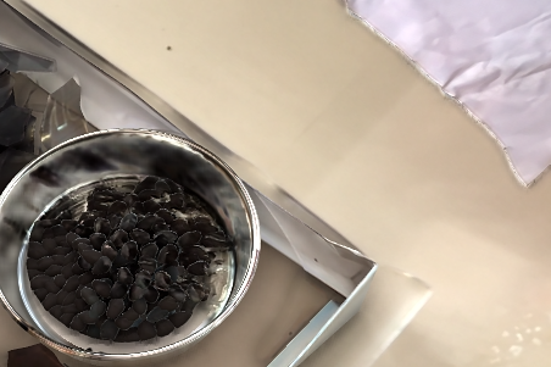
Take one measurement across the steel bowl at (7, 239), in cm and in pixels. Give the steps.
True span ≈ 21.2 cm
Edges: (6, 186), (238, 302)
Span in the image = √((238 - 6)² + (302 - 186)²) = 259 px
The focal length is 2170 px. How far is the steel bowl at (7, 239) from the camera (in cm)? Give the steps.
Depth = focal length · true span / span in the image = 2170 · 21.2 / 259 = 177.6 cm
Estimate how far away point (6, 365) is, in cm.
169.8
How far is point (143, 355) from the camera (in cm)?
164.1
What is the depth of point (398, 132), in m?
1.79
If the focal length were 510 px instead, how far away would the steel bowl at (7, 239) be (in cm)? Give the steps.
Depth = focal length · true span / span in the image = 510 · 21.2 / 259 = 41.7 cm
